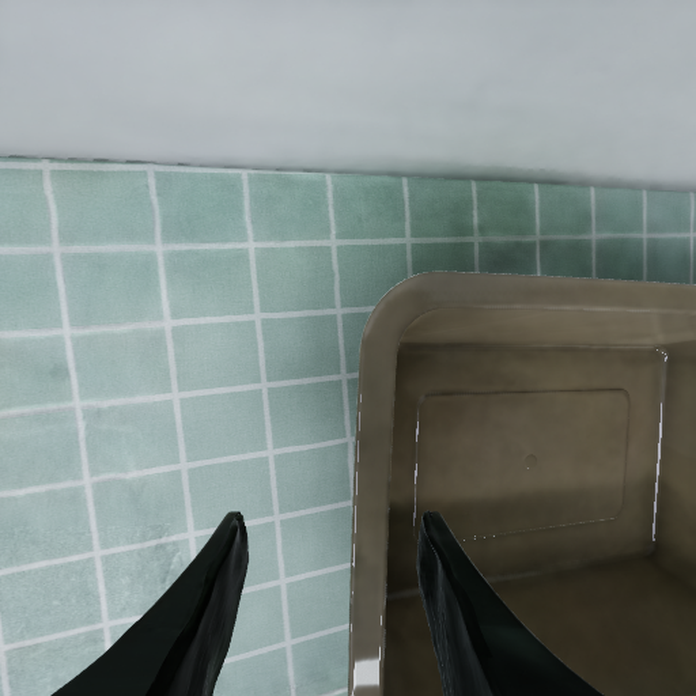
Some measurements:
further back: the spot at pixel 411,332 or the spot at pixel 585,288	The spot at pixel 411,332.
the spot at pixel 356,532 depth estimate	16.2 cm.
Euclidean distance the spot at pixel 585,288 to the spot at pixel 356,532	14.4 cm.
farther one between the spot at pixel 427,189 and the spot at pixel 6,2	The spot at pixel 427,189.
the spot at pixel 21,689 range from camera	21.3 cm.
the spot at pixel 38,336 depth from viewpoint	20.6 cm.
the spot at pixel 411,332 distance from the spot at pixel 6,2	18.6 cm.
